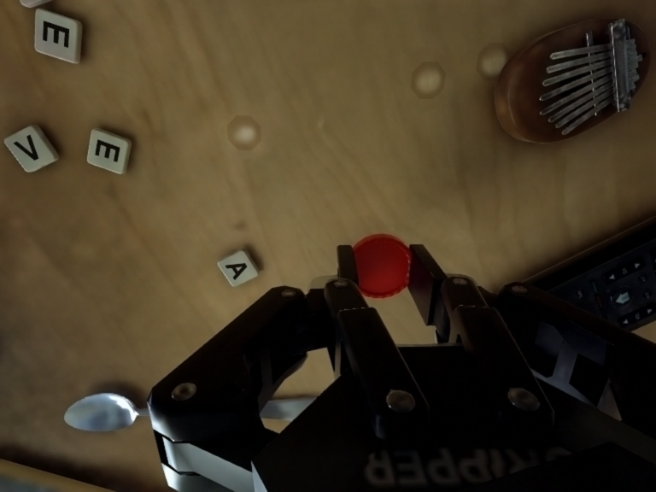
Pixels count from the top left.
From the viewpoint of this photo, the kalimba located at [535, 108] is 17.7 centimeters away.
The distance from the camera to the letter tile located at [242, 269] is 21.4 centimeters.
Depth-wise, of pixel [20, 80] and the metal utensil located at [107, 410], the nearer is pixel [20, 80].
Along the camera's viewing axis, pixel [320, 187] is 20.3 centimeters out.
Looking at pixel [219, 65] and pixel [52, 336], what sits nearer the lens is pixel [219, 65].
